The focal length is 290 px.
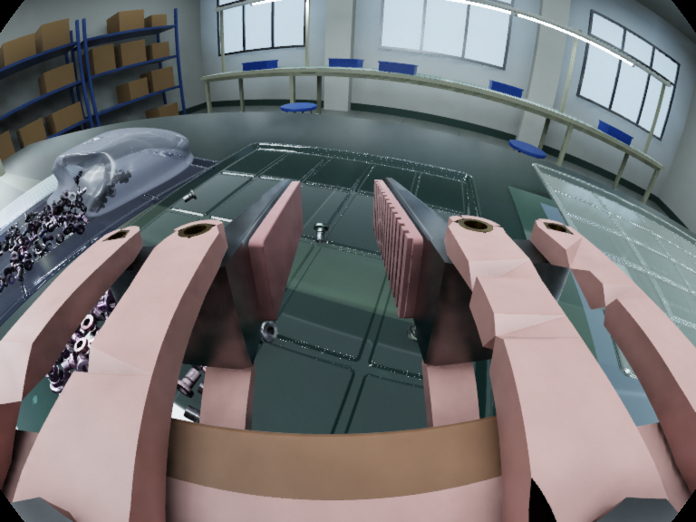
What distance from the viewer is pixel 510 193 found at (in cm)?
25.4

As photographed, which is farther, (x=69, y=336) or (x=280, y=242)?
(x=280, y=242)

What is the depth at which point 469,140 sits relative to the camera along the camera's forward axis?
0.40 meters

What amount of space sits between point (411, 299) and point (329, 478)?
0.05 metres

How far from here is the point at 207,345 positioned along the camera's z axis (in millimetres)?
47

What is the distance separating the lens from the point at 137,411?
0.01m

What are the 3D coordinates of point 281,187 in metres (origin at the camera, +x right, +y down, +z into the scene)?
(-0.022, -0.024, 0.089)

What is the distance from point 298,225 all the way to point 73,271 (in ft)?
0.24

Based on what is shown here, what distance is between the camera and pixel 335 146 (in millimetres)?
320

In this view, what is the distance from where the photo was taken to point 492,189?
25.5 cm

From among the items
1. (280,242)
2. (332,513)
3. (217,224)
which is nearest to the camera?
(332,513)

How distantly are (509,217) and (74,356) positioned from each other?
1.008ft

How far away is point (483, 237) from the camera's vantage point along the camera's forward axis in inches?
1.50

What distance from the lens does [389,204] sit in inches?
2.87

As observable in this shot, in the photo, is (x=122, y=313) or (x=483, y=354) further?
(x=483, y=354)

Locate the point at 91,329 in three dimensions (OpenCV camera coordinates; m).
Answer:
(-0.129, 0.034, 0.101)
